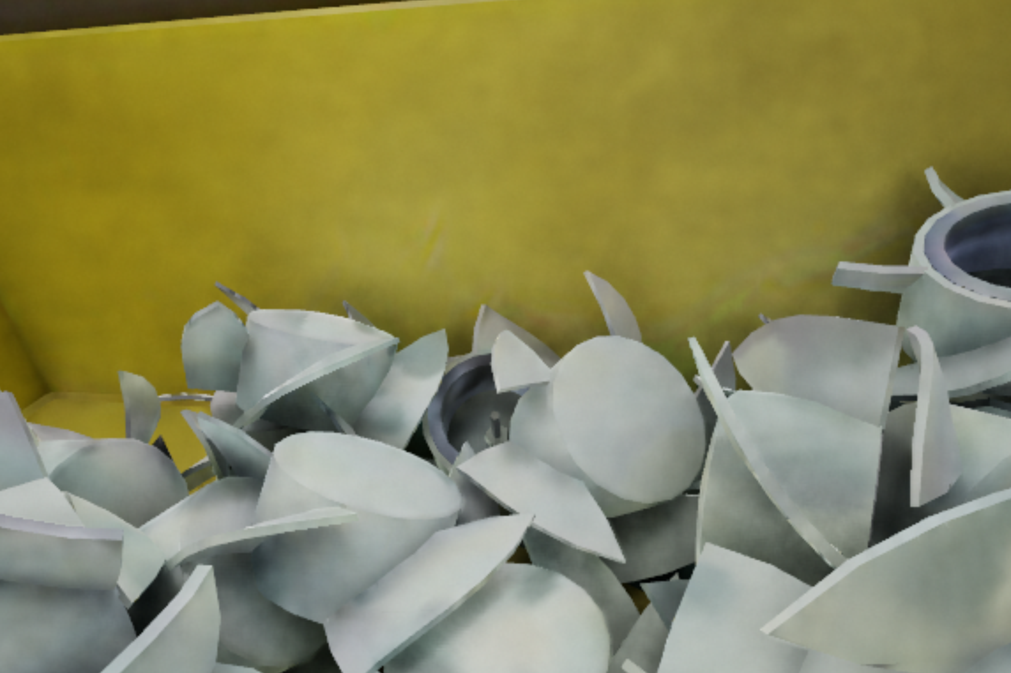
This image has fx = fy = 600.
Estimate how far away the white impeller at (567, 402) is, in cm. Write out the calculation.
Real size ~ 3.4 cm
Edge pixels: (491, 354), (694, 483)
Size in the image = sqrt((694 - 491)**2 + (483 - 354)**2) = 241 px
Depth = focal length * real size / size in the image = 600 * 3.4 / 241 = 8.5 cm
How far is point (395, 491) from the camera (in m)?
0.071
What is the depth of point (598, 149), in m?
0.104
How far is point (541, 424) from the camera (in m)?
0.084
